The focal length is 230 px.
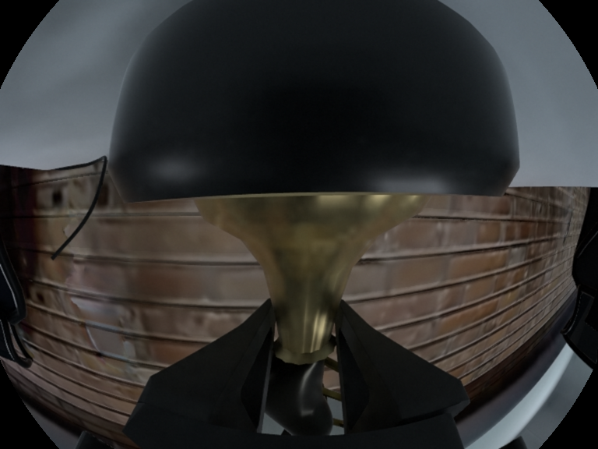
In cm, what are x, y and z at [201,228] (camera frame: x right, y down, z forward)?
(-11.6, 0.4, 25.1)

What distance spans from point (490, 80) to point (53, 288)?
506 millimetres

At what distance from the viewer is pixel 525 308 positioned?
0.43 m

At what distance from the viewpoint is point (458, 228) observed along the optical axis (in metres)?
0.32

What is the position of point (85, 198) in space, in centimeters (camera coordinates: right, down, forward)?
(-30.1, -3.7, 21.6)

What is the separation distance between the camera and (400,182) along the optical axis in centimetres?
2.2

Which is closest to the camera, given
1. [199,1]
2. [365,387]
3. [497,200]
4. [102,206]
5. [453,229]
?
[199,1]

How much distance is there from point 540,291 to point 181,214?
106.3 cm

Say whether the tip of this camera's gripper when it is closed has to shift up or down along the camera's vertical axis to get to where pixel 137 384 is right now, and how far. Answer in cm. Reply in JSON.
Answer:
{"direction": "down", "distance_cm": 24.1}

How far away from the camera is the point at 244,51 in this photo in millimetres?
18

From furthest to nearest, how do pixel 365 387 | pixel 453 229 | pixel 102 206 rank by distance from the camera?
pixel 453 229, pixel 102 206, pixel 365 387

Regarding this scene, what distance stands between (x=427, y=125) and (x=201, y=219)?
265 mm

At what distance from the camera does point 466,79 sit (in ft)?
0.06

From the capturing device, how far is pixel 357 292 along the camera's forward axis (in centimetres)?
29.4

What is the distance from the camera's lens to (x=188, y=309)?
0.26 m

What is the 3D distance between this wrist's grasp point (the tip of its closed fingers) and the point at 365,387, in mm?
50

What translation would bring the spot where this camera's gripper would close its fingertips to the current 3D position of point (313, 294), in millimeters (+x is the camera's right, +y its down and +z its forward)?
(2, -18, -34)

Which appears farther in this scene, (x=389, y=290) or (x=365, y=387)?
(x=389, y=290)

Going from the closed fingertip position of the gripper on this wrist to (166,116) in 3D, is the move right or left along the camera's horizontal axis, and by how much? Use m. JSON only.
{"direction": "left", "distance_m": 0.018}

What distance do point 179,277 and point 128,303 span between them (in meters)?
0.10

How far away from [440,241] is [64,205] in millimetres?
591

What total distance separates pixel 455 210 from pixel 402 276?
147mm

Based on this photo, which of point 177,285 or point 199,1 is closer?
point 199,1

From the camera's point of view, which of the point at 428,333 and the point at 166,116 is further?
the point at 428,333

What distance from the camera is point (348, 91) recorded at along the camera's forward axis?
17mm

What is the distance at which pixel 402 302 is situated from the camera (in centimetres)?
31.1

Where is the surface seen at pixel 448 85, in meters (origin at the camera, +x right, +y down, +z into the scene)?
(0.016, -0.015, 0.018)
